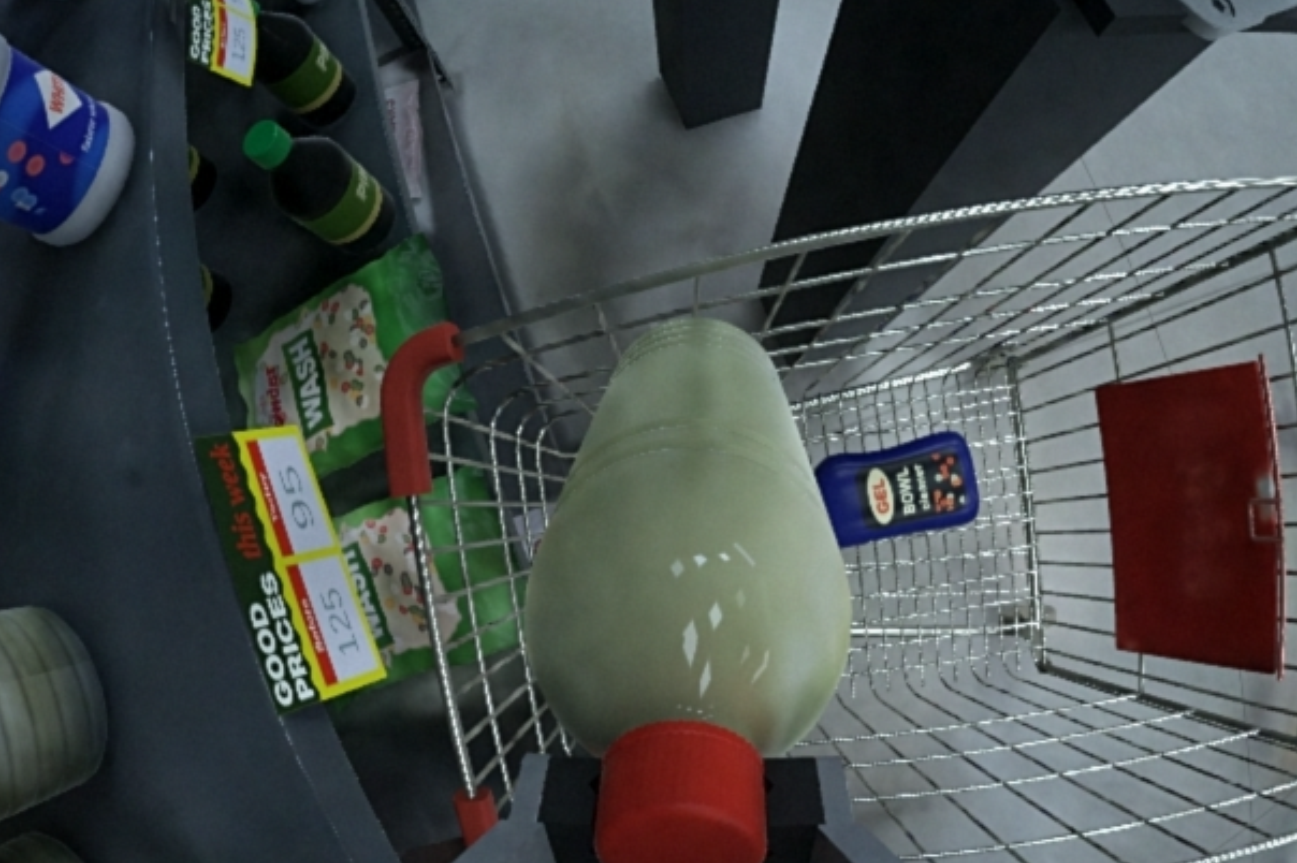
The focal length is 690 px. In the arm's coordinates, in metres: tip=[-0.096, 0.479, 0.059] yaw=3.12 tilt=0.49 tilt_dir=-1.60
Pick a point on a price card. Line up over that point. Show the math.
Price card: at (235, 26)
Where the gripper would land: (689, 665)
Offset right in the image: about -0.247 m
Offset up in the image: about 0.303 m
Image right, in the arm's axes = (cos(yaw), sin(yaw)) = (cos(3.12), sin(3.12)) = (-1.000, 0.022)
Image up, in the arm's axes = (-sin(yaw), cos(yaw)) = (-0.022, -1.000)
Move = offset right * image right + offset up * image up = -0.247 * (-1.000, 0.022) + 0.303 * (-0.022, -1.000) = (0.240, -0.308) m
Goal = tip + move = (-0.096, 0.479) + (0.240, -0.308) = (0.144, 0.171) m
Length of the move = sqrt(0.240^2 + (-0.308)^2) = 0.390 m
Lined up before the move (within 0.02 m)? 0.390 >= 0.02, so no
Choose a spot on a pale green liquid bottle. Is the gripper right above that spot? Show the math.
Pale green liquid bottle: at (709, 587)
Where the gripper would land: (689, 665)
Offset right in the image: about 0.005 m
Offset up in the image: about 0.036 m
Image right, in the arm's axes = (cos(yaw), sin(yaw)) = (cos(3.12), sin(3.12)) = (-1.000, 0.022)
Image up, in the arm's axes = (-sin(yaw), cos(yaw)) = (-0.022, -1.000)
Move = offset right * image right + offset up * image up = 0.005 * (-1.000, 0.022) + 0.036 * (-0.022, -1.000) = (-0.006, -0.036) m
Goal = tip + move = (-0.096, 0.479) + (-0.006, -0.036) = (-0.102, 0.443) m
Length of the move = sqrt((-0.006)^2 + (-0.036)^2) = 0.036 m
Lined up (within 0.02 m)? 0.036 >= 0.02, so no
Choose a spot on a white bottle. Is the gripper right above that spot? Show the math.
White bottle: at (35, 170)
Where the gripper would land: (689, 665)
Offset right in the image: about -0.246 m
Offset up in the image: about 0.175 m
Image right, in the arm's axes = (cos(yaw), sin(yaw)) = (cos(3.12), sin(3.12)) = (-1.000, 0.022)
Image up, in the arm's axes = (-sin(yaw), cos(yaw)) = (-0.022, -1.000)
Move = offset right * image right + offset up * image up = -0.246 * (-1.000, 0.022) + 0.175 * (-0.022, -1.000) = (0.242, -0.180) m
Goal = tip + move = (-0.096, 0.479) + (0.242, -0.180) = (0.146, 0.299) m
Length of the move = sqrt(0.242^2 + (-0.180)^2) = 0.302 m
Lined up (within 0.02 m)? 0.302 >= 0.02, so no
